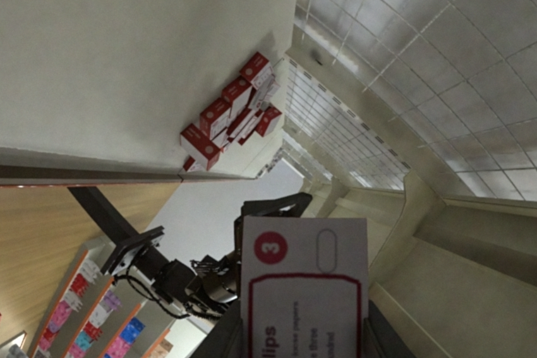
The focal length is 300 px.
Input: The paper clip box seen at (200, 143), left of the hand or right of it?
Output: Left
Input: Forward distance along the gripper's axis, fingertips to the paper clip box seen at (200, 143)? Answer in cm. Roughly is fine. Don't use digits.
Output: Twenty-eight centimetres
